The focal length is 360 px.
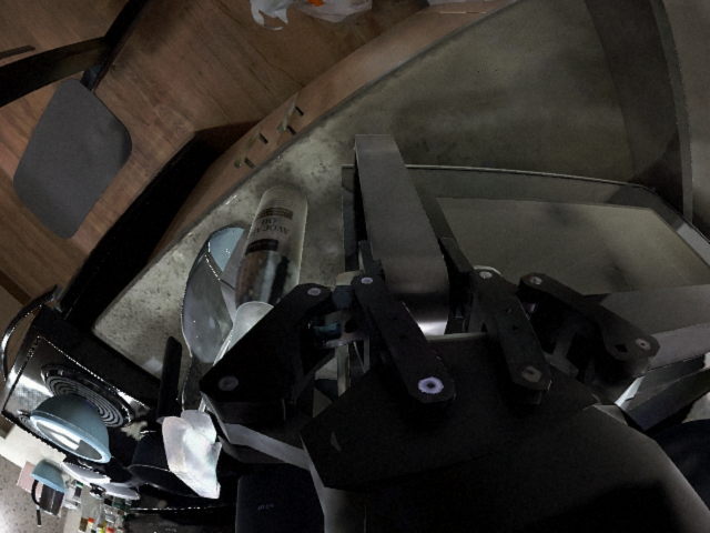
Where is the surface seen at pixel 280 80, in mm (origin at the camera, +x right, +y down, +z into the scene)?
(-245, -608, 1059)

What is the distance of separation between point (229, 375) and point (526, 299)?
4.06 inches

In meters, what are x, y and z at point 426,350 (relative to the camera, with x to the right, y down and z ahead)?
(0.017, 0.020, 0.085)

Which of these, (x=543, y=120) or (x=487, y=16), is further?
(x=543, y=120)

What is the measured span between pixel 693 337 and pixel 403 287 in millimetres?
199

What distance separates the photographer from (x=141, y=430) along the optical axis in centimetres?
63.9

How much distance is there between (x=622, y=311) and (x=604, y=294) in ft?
0.055

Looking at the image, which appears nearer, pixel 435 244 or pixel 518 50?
pixel 435 244

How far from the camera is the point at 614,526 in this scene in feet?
0.084

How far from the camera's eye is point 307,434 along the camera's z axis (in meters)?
0.074

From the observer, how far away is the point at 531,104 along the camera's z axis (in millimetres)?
324

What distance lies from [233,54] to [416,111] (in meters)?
0.961

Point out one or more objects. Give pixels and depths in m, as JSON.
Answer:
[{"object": "slim spray bottle", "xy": [265, 274], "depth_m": 0.261}, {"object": "light blue round kitchenware", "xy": [89, 448], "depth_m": 0.499}, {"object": "bowl", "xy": [79, 416], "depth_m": 0.486}]

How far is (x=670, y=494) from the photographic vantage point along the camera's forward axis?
0.031 m

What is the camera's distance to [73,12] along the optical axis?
77.9cm

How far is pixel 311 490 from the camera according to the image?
0.447 m

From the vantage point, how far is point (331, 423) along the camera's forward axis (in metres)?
0.076

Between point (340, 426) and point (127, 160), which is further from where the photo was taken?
point (127, 160)
